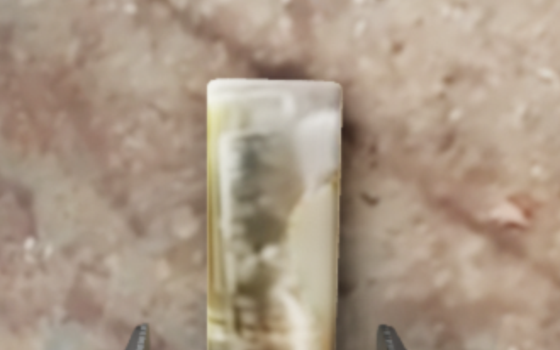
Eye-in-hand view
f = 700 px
The camera sees the lighter seen at (270, 189) at a depth of 13 cm.
Measured in 3D, the distance from the spot at pixel (389, 141) to the lighter seen at (270, 189) is 3 cm.
From where the picture was taken, the spot at pixel (348, 11) is about 14 cm away.
The camera sees the spot at pixel (299, 213) at a depth of 13 cm.
The spot at pixel (299, 213) lies at a distance from the spot at pixel (362, 84) of about 3 cm.
